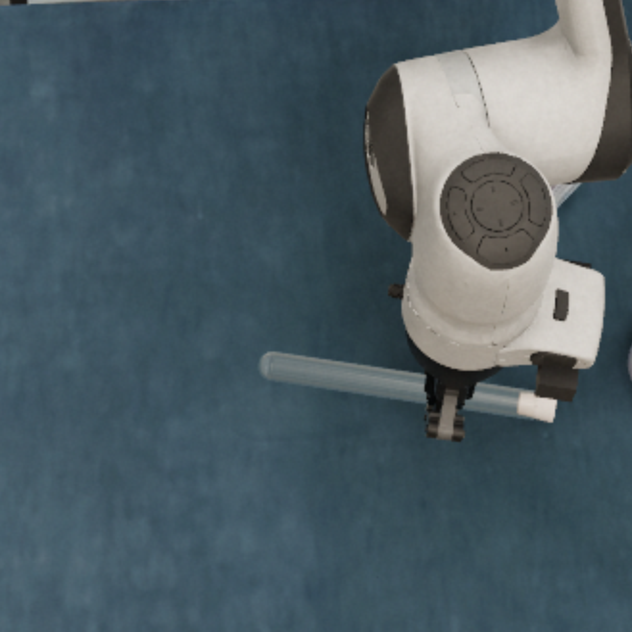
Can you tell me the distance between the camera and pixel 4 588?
2037mm

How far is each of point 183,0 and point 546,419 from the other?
440 millimetres

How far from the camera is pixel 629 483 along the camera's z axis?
2.09m

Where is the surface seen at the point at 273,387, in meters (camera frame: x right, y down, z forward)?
(-0.031, 0.052, 2.101)

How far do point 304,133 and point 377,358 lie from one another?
187 millimetres

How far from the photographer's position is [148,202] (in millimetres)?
2148

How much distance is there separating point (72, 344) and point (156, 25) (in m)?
0.27

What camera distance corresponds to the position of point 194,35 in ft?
7.21

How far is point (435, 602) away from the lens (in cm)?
204.9

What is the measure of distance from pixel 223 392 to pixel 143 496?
0.10 m

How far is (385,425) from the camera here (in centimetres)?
209.5

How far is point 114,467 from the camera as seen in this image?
2.07 meters

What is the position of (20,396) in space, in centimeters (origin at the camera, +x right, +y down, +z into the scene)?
(-21.5, 5.9, 208.9)

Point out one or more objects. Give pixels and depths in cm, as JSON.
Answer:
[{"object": "clear test tube", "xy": [300, 365], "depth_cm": 205.5}]

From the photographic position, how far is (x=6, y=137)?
2.16 meters
